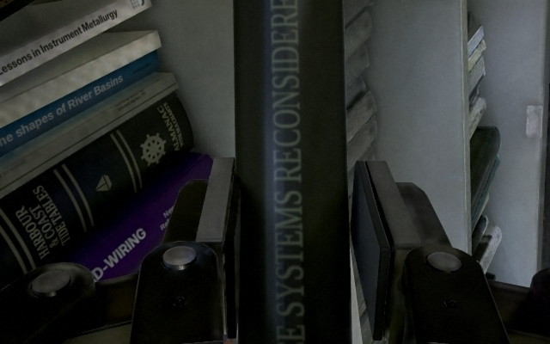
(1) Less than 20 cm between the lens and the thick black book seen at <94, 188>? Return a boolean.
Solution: False
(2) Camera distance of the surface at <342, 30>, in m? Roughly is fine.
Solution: From the lens, the surface at <342, 30> is about 0.11 m away.
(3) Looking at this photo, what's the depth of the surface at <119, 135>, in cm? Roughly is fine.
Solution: The camera is separated from the surface at <119, 135> by 37 cm.
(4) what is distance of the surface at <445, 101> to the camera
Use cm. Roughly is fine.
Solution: The range from the camera to the surface at <445, 101> is 65 cm.
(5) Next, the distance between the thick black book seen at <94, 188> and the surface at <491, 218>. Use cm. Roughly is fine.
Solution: The Euclidean distance from the thick black book seen at <94, 188> to the surface at <491, 218> measures 95 cm.
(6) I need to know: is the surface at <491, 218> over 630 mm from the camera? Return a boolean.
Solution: True
